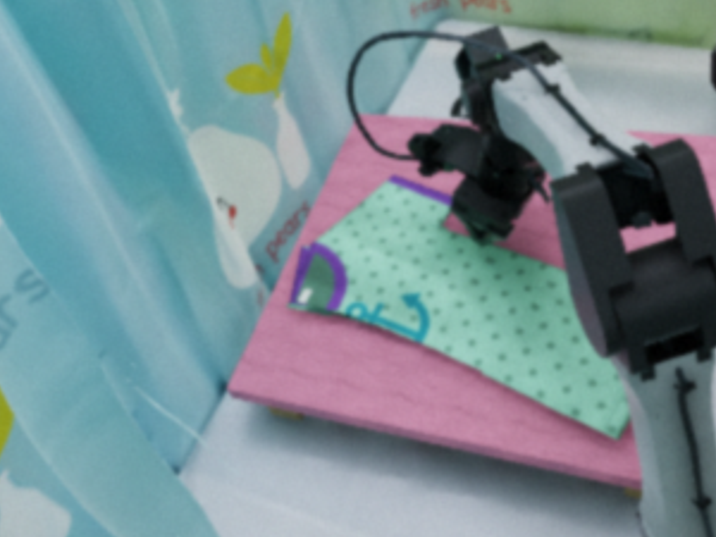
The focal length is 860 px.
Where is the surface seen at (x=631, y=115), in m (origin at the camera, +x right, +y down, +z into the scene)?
(0.383, -0.216, 1.208)

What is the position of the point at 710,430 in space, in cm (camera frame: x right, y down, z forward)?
(24.6, 11.2, 62.4)

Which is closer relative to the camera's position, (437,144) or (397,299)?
(437,144)

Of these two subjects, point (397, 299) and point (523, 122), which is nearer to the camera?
point (523, 122)

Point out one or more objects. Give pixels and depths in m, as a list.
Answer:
- board (368,378): 0.942 m

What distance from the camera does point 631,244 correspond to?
970mm

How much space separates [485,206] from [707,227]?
34.0 cm

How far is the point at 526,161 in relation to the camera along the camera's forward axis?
790 mm

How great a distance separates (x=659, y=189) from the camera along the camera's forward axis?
58.0cm

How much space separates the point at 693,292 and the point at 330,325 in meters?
0.502

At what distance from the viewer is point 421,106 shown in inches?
52.01

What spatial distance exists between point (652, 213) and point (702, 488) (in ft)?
0.673

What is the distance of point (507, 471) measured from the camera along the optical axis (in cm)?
93.7

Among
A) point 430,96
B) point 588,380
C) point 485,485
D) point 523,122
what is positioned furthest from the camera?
point 430,96

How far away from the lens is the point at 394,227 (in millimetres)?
1055

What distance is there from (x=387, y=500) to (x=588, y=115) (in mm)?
499

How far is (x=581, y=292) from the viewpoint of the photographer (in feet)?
1.919

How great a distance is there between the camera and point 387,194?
3.594ft
